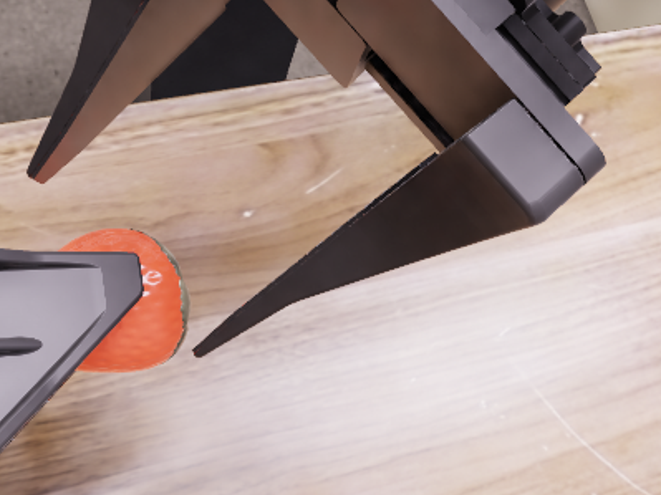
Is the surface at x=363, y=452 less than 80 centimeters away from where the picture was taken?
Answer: yes
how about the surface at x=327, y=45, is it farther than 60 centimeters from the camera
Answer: no
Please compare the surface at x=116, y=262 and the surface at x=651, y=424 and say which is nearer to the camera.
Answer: the surface at x=116, y=262
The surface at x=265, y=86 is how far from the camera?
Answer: 45.0 centimeters
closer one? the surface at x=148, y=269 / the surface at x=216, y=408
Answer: the surface at x=148, y=269
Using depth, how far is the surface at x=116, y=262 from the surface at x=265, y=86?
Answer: 22.1 centimeters
